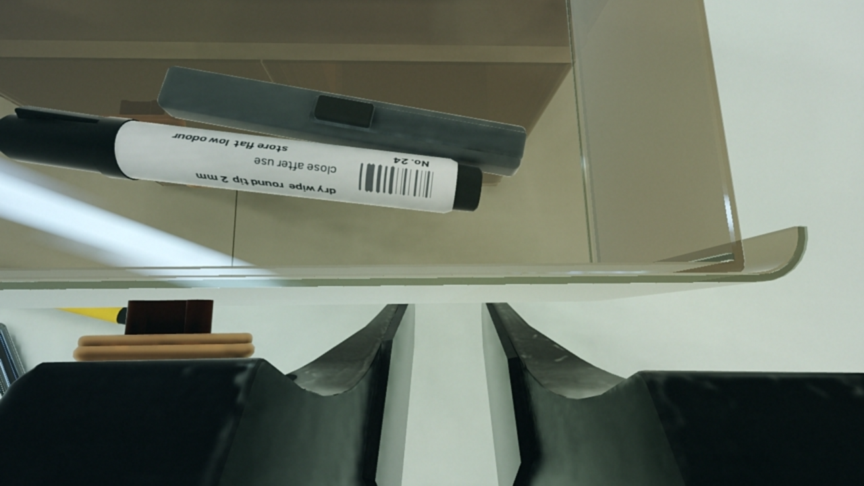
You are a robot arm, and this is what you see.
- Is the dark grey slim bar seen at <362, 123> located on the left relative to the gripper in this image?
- Yes.
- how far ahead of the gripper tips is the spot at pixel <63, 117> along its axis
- 1.3 cm.
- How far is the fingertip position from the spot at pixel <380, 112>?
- 6.1 cm.
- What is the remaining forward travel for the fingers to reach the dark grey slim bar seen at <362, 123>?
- 1.8 cm.
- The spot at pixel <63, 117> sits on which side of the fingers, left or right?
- Left.
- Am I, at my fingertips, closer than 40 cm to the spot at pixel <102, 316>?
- Yes.
